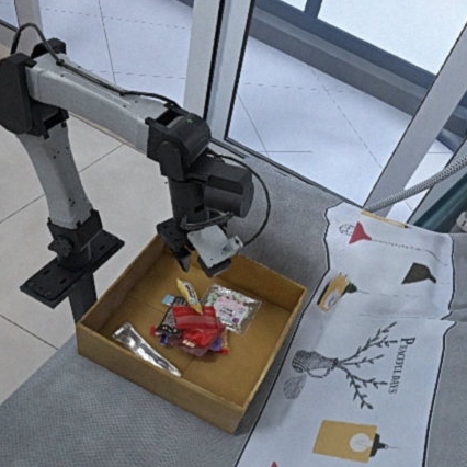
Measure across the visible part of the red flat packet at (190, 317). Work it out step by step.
True size ≈ 8.0 cm
Opposite edges: (174, 317), (215, 317)
Apparent size = 215 - 174 = 41 px
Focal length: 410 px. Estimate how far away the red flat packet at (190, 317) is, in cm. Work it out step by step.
Depth = focal length · true size / apparent size = 410 · 8.0 / 41 = 80.0 cm
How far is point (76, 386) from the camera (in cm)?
71.8
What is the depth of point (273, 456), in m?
0.69
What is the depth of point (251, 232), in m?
0.91
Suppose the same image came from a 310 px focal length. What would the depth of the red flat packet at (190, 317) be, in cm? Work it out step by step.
Depth = focal length · true size / apparent size = 310 · 8.0 / 41 = 60.5 cm
